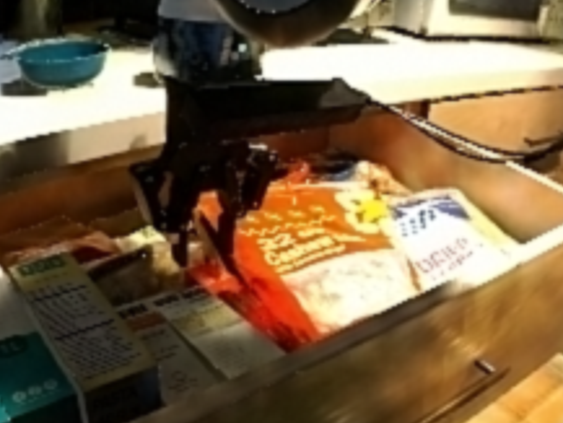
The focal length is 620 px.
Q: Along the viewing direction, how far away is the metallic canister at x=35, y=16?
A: Its depth is about 964 millimetres.
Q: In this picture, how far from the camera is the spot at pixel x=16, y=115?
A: Approximately 608 millimetres.
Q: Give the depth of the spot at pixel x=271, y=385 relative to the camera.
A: 349 millimetres from the camera.
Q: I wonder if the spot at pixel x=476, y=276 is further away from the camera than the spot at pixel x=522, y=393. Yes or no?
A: No
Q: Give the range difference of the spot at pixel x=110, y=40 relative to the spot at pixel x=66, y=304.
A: The spot at pixel x=110, y=40 is 523 millimetres farther back.
